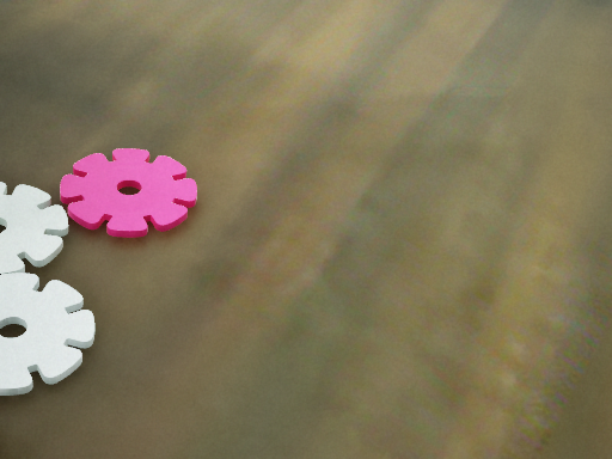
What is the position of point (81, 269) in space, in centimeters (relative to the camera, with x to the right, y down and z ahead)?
(-4.9, 0.9, 21.8)

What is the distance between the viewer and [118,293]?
0.214 m

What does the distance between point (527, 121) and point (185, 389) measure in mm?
142

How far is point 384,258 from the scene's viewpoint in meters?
0.233

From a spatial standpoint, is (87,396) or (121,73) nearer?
(87,396)

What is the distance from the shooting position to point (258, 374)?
0.659ft

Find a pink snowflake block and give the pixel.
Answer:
(85, 190)

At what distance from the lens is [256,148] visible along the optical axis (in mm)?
261

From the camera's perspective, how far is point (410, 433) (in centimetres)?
19.4

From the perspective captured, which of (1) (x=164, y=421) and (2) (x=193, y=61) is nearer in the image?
(1) (x=164, y=421)

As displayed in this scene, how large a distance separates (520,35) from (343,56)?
0.215 feet

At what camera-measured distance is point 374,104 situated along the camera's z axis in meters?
0.285

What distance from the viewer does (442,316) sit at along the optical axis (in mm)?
221

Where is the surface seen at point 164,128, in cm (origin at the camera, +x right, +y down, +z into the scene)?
(-3.7, -2.7, 26.3)

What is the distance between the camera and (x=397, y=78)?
29.8cm

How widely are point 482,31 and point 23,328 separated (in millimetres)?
190

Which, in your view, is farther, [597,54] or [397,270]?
[597,54]

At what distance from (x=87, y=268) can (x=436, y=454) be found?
85 mm
